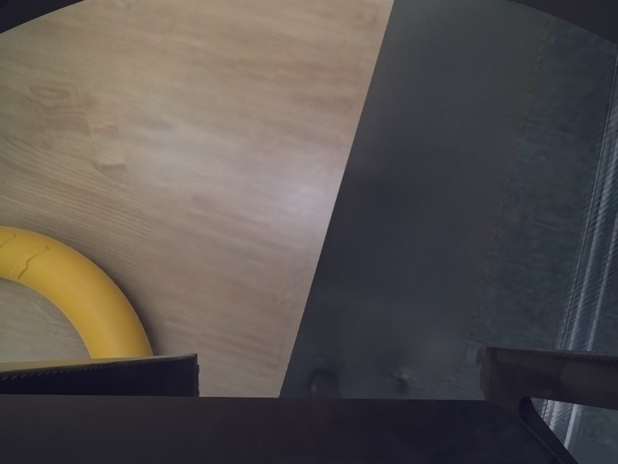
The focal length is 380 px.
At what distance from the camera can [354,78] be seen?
0.33 m

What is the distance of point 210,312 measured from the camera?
31.3cm

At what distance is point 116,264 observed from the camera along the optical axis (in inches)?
12.53

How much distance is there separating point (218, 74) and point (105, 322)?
222mm

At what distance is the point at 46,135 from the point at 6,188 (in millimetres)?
56

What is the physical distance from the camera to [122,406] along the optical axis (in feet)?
0.09

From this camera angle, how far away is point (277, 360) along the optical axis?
30.9cm

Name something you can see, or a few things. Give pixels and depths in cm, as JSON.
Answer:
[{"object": "yellow ring", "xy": [96, 300], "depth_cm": 27.6}]

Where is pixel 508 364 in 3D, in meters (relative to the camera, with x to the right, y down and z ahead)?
(0.048, 0.032, 0.092)

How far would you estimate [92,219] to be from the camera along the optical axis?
32.2 centimetres

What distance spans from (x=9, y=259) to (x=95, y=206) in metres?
0.07

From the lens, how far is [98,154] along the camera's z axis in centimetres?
32.8

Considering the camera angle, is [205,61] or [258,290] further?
[205,61]

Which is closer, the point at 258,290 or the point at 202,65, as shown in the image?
the point at 258,290

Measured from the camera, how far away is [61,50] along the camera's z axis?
33.8 centimetres

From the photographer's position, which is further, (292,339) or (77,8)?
(77,8)

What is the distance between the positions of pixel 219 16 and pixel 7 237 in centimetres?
24.9

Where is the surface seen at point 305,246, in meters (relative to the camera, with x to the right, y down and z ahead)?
(-0.003, 0.012, 0.318)
